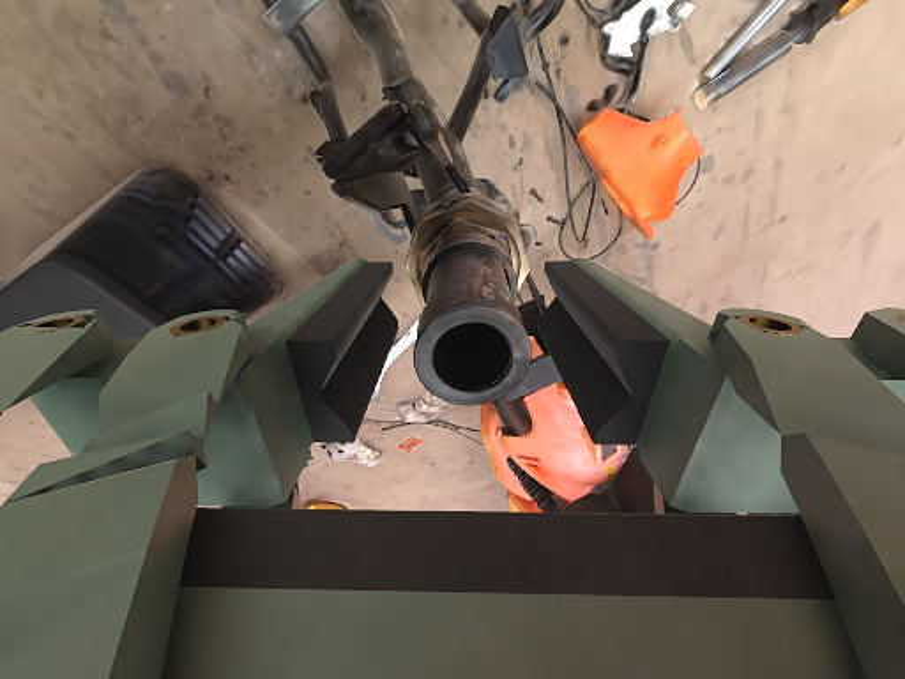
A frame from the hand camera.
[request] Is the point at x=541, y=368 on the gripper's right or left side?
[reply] right
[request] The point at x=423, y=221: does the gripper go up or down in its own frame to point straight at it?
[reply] up
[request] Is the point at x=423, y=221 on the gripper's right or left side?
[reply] left
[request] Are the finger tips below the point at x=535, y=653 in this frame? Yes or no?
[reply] no
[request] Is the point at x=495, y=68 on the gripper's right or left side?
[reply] right
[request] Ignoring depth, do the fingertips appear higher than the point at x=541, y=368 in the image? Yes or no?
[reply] yes
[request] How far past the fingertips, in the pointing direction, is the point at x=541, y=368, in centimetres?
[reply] 5.5 cm
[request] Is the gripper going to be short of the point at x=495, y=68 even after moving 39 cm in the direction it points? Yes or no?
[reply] no
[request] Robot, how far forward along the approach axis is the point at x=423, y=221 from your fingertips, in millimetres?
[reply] 27 mm
